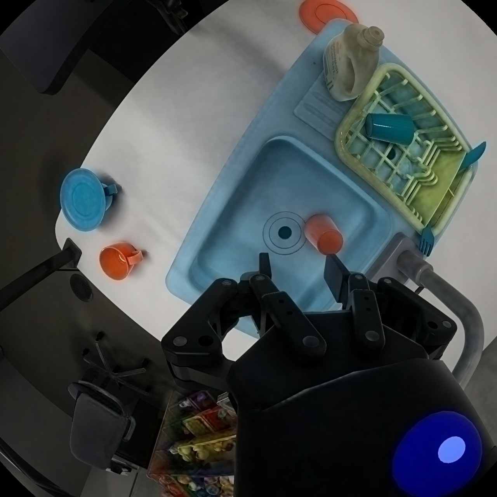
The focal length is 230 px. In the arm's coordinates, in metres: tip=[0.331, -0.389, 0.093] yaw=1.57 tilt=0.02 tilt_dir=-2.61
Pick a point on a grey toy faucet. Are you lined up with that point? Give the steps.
Grey toy faucet: at (408, 265)
Going straight down, the gripper lands at: (281, 223)
Gap right in the picture ~ 0.129 m
Gap up in the picture ~ -0.014 m
Picture right, in the arm's axes = (cos(yaw), sin(yaw)) = (cos(1.57), sin(1.57)) = (0.001, 1.000)
Picture up, in the arm's axes = (-sin(yaw), cos(yaw)) = (-1.000, 0.001)
Move = gap right * picture right + gap up * picture up = 0.129 * (0.001, 1.000) + (-0.014) * (-1.000, 0.001) = (0.014, 0.129) m
Target = tip + move = (0.331, -0.389) + (0.014, 0.129) = (0.345, -0.260) m
Distance to move = sqrt(0.014**2 + 0.129**2) = 0.130 m
Lined up (within 0.02 m)? 0.130 >= 0.02, so no
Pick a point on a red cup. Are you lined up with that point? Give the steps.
Red cup: at (319, 228)
Going straight down, the gripper lands at: (281, 223)
Gap right in the picture ~ 0.039 m
Gap up in the picture ~ 0.007 m (measured in the arm's xy plane; from this camera angle, the point appears below the landing spot)
Picture right, in the arm's axes = (cos(yaw), sin(yaw)) = (cos(1.57), sin(1.57)) = (0.001, 1.000)
Picture up, in the arm's axes = (-sin(yaw), cos(yaw)) = (-1.000, 0.001)
Move = gap right * picture right + gap up * picture up = 0.039 * (0.001, 1.000) + 0.007 * (-1.000, 0.001) = (-0.007, 0.039) m
Target = tip + move = (0.331, -0.389) + (-0.007, 0.039) = (0.324, -0.350) m
Distance to move = sqrt((-0.007)**2 + 0.039**2) = 0.040 m
Lined up (within 0.02 m)? 0.040 >= 0.02, so no
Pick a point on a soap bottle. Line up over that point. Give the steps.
Soap bottle: at (344, 63)
Going straight down, the gripper lands at: (281, 223)
Gap right in the picture ~ 0.036 m
Gap up in the picture ~ 0.161 m
Picture right, in the arm's axes = (cos(yaw), sin(yaw)) = (cos(1.57), sin(1.57)) = (0.001, 1.000)
Picture up, in the arm's axes = (-sin(yaw), cos(yaw)) = (-1.000, 0.001)
Move = gap right * picture right + gap up * picture up = 0.036 * (0.001, 1.000) + 0.161 * (-1.000, 0.001) = (-0.161, 0.036) m
Target = tip + move = (0.331, -0.389) + (-0.161, 0.036) = (0.170, -0.353) m
Distance to move = sqrt((-0.161)**2 + 0.036**2) = 0.165 m
Lined up before moving (within 0.02 m)? 0.165 >= 0.02, so no
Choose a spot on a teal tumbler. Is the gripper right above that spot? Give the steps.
Teal tumbler: at (379, 122)
Going straight down, the gripper lands at: (281, 223)
Gap right in the picture ~ 0.107 m
Gap up in the picture ~ 0.134 m
Picture right, in the arm's axes = (cos(yaw), sin(yaw)) = (cos(1.57), sin(1.57)) = (0.001, 1.000)
Picture up, in the arm's axes = (-sin(yaw), cos(yaw)) = (-1.000, 0.001)
Move = gap right * picture right + gap up * picture up = 0.107 * (0.001, 1.000) + 0.134 * (-1.000, 0.001) = (-0.134, 0.107) m
Target = tip + move = (0.331, -0.389) + (-0.134, 0.107) = (0.197, -0.282) m
Distance to move = sqrt((-0.134)**2 + 0.107**2) = 0.171 m
Lined up (within 0.02 m)? 0.171 >= 0.02, so no
